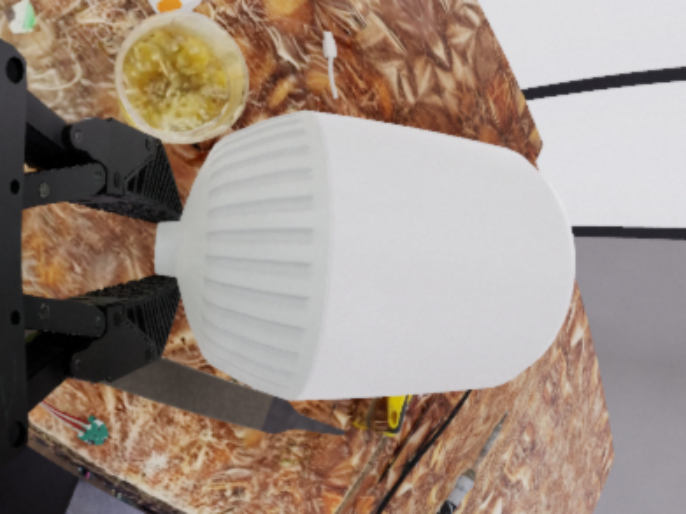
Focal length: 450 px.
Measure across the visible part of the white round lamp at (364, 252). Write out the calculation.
Physical size ≈ 10.8 cm
Edge pixels: (359, 117), (370, 397)
Size in pixels = √((370 − 359)² + (397 − 117)²) = 280 px
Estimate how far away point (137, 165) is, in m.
0.14
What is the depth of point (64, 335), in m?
0.12
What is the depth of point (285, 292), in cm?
13.7
